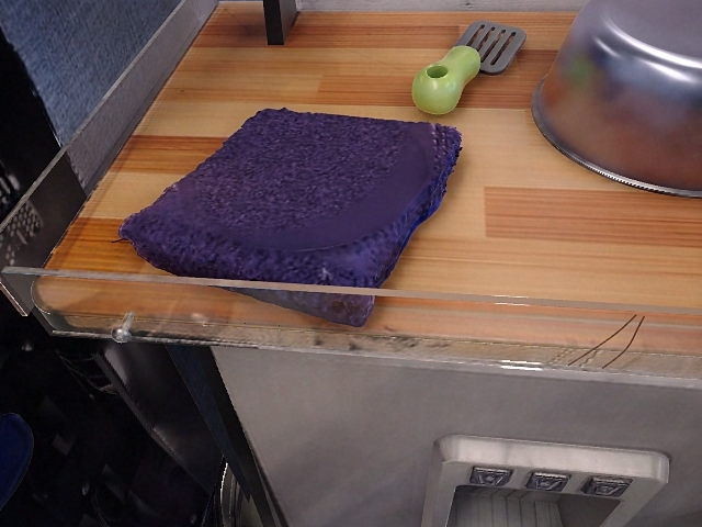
Prompt: The purple cloth seen at (333,220) is how far from the camera (cm)?
Response: 20.4

Prompt: Depth reading at the spatula seen at (440,94) (cm)?
Response: 26.0

Prompt: What's the camera depth reading for the spot at pixel (223,204) (cm)?
Response: 21.7

Prompt: Estimate the distance between the camera and the spot at pixel (312,157). In cm, please.
Response: 23.2

